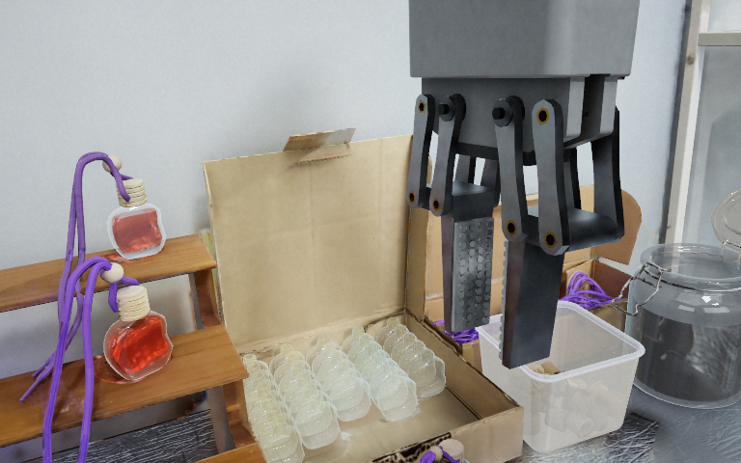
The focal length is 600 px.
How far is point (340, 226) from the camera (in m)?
0.588
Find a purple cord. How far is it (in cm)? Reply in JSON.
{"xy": [84, 449], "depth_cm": 32.8}
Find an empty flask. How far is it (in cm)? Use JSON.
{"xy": [395, 391], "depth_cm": 55.4}
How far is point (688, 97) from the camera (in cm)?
73.5
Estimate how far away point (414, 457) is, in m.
0.463
